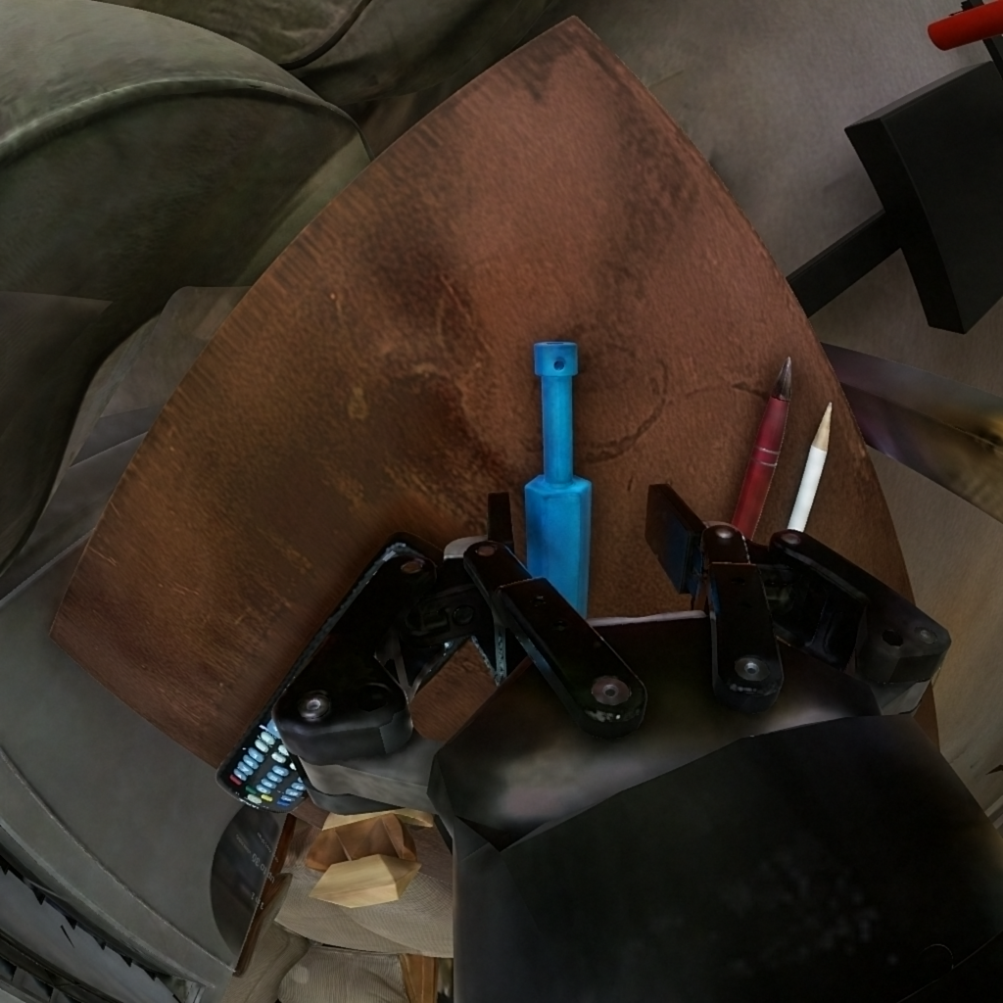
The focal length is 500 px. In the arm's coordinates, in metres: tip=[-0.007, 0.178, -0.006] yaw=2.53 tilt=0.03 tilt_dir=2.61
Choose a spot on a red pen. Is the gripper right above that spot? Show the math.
Red pen: pixel (746, 502)
Going straight down, the gripper lands at: (569, 493)
Offset right in the picture ≈ 0.072 m
Offset up in the picture ≈ -0.006 m
Picture right, in the arm's axes = (cos(yaw), sin(yaw)) = (cos(2.53), sin(2.53)) = (-0.819, 0.574)
Picture up, in the arm's axes = (-sin(yaw), cos(yaw)) = (-0.574, -0.819)
Move = offset right × picture right + offset up × picture up = 0.072 × (-0.819, 0.574) + (-0.006) × (-0.574, -0.819) = (-0.056, 0.046) m
Target = tip + move = (-0.007, 0.178) + (-0.056, 0.046) = (-0.063, 0.224) m
Distance to move = √((-0.056)² + 0.046²) = 0.072 m
Lined up (within 0.02 m)? 0.072 ≥ 0.02, so no
